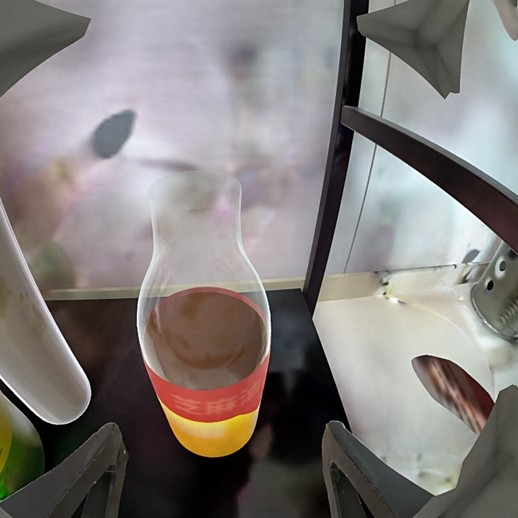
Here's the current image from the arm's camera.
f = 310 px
### the move, not forward, that aims the claw at point [199, 392]?
left: 0.8 cm, then up: 1.1 cm

### How far are the gripper fingertips from point [367, 280]?
25.9 cm

### Which direction and how far sideways to align the fingertips with point [447, 325]?
right: 24.5 cm

